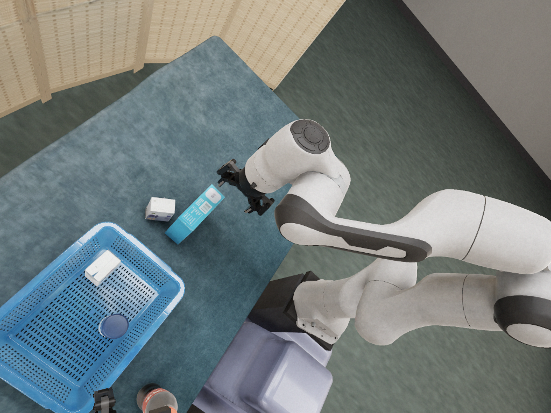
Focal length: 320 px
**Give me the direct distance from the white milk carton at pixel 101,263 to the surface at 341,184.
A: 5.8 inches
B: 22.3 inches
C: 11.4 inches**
B

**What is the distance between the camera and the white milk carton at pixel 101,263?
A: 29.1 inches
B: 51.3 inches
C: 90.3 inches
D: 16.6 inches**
A

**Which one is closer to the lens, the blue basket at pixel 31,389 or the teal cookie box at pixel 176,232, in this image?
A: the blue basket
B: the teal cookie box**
A

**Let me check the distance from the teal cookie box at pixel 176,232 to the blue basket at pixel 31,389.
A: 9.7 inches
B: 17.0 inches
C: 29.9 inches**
B

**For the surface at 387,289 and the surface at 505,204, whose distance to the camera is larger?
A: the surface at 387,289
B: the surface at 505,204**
A

